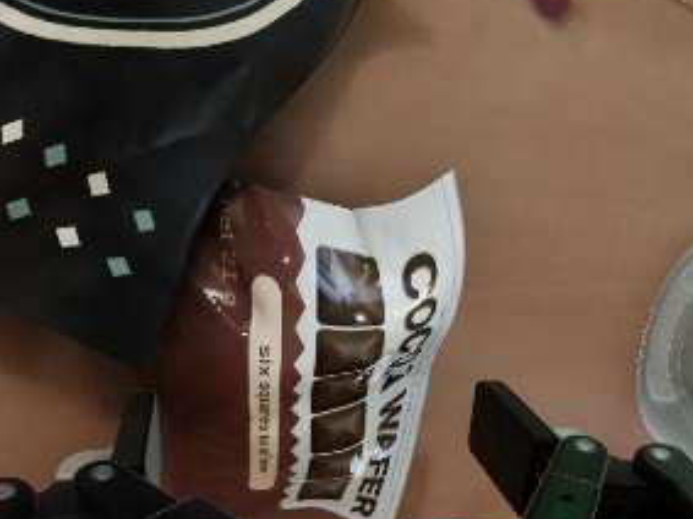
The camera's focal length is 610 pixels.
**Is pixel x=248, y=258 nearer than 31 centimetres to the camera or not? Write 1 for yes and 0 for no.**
1

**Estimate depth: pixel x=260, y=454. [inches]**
~6 inches

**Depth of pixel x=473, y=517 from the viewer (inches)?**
~9 inches

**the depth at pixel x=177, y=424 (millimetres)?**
~154 millimetres

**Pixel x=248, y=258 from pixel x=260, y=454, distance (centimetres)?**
~5 centimetres

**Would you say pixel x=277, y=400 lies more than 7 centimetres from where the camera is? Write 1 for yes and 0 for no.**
1

